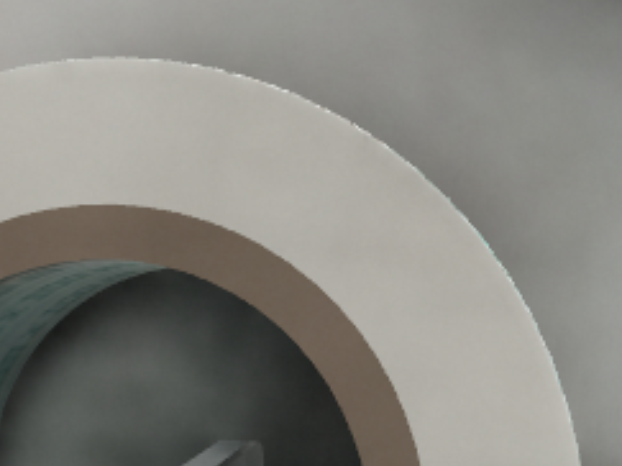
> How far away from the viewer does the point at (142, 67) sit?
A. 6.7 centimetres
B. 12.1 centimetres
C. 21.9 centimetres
B
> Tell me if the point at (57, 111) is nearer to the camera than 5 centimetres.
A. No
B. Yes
A
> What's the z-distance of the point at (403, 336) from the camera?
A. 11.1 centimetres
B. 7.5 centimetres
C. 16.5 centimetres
A
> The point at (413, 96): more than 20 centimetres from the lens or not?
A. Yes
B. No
B
